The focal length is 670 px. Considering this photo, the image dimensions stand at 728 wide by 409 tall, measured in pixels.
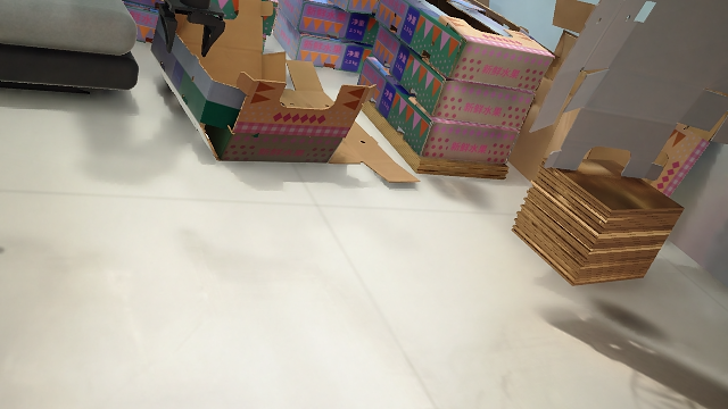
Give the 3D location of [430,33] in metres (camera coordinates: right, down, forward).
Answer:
(0.149, -0.383, 1.494)

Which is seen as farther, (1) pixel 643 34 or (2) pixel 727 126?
(2) pixel 727 126

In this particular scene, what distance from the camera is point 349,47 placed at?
6.522ft

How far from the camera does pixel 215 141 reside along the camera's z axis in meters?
1.296

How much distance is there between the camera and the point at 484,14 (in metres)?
1.719

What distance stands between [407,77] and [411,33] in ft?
0.337

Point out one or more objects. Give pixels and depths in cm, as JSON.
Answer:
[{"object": "fruit box", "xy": [487, 145], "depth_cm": 157.6}, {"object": "colourful box", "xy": [455, 36], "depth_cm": 141.1}, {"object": "large colourful cardboard", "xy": [638, 101], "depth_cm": 125.4}]

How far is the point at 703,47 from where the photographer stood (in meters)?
1.200

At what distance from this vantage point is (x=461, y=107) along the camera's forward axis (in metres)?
1.496

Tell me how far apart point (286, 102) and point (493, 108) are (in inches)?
19.96

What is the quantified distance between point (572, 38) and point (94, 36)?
3.973 ft

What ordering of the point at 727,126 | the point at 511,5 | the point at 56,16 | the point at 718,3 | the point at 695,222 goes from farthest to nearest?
the point at 511,5, the point at 695,222, the point at 727,126, the point at 56,16, the point at 718,3

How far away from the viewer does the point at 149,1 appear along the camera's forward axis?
1.699 metres

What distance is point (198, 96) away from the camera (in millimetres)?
1256

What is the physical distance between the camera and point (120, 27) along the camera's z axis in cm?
128.0

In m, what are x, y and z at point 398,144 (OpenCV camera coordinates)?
(0.083, -0.142, 1.594)

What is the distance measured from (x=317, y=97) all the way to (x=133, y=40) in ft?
1.814

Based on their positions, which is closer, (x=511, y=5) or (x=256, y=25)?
(x=256, y=25)
